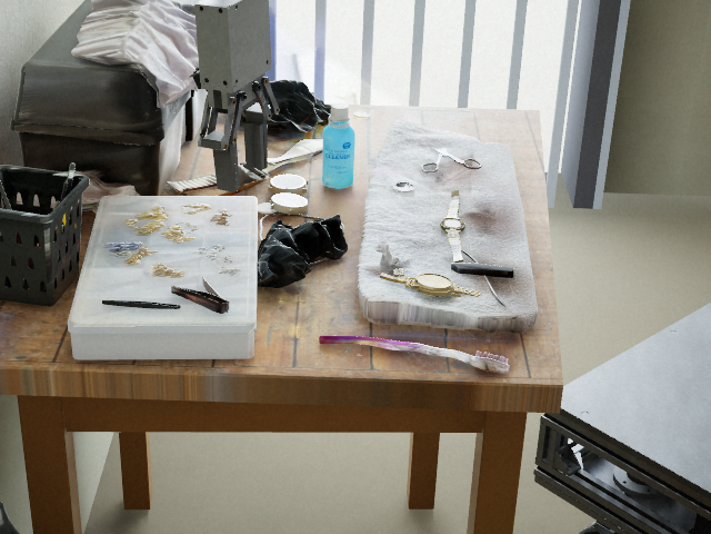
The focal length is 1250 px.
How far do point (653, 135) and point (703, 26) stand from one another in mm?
302

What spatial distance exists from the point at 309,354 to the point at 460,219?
0.325 m

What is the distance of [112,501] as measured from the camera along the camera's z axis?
83.27 inches

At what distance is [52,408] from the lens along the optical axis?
1271 mm

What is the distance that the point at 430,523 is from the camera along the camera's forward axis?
6.862 feet

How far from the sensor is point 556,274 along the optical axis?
113.15 inches

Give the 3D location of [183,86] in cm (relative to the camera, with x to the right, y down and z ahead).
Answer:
(-20.5, -21.6, 148.8)

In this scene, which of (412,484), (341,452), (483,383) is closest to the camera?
(483,383)

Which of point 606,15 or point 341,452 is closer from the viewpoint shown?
point 341,452

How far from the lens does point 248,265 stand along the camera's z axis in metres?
1.310

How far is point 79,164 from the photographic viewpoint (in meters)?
1.496

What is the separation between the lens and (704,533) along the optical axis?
1.588m

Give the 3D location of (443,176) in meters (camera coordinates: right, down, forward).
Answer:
(0.113, -0.116, 1.591)

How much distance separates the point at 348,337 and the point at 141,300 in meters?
0.209

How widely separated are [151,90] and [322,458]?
3.166ft

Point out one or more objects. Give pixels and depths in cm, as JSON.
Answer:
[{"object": "silver jewellery", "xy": [212, 255], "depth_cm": 132.3}, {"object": "toothbrush", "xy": [484, 361], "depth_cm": 122.3}, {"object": "white towel", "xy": [391, 208], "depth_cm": 149.9}, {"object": "clear organiser box", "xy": [221, 333], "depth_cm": 121.3}, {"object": "gold watch", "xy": [450, 228], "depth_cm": 144.7}]

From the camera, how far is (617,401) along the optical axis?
1682 mm

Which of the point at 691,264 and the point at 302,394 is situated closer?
the point at 302,394
